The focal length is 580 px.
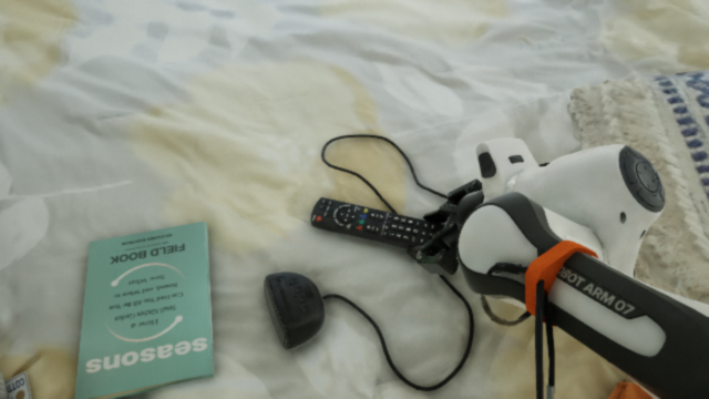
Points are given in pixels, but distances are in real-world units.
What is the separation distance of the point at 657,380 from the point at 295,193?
61.3 centimetres

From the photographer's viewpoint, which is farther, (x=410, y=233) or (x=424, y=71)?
(x=424, y=71)

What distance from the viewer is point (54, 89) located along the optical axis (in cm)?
102.3

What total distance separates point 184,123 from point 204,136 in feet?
0.17

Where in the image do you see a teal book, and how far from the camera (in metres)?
(147, 341), 0.728 metres

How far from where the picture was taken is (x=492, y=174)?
2.167 feet

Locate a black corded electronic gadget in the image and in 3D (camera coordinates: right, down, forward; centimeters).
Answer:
(297, 316), at (-7.1, 14.6, 72.4)

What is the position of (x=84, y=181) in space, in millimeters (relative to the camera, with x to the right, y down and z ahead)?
(-424, -29, 912)

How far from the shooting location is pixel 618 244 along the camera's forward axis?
535 millimetres

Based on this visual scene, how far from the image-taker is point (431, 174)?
3.052ft

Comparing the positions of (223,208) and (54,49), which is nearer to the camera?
(223,208)

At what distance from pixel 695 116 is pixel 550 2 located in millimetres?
491

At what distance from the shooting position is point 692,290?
682 mm

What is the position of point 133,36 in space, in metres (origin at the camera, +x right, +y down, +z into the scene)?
(-0.426, -0.315, 1.118)

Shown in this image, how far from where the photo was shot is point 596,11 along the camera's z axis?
3.786 ft

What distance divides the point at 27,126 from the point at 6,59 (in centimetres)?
19.1

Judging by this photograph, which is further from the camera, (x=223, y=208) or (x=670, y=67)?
(x=670, y=67)

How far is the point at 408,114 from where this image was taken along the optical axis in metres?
1.01

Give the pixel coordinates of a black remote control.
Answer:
[365, 222]

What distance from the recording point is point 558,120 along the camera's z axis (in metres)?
1.00
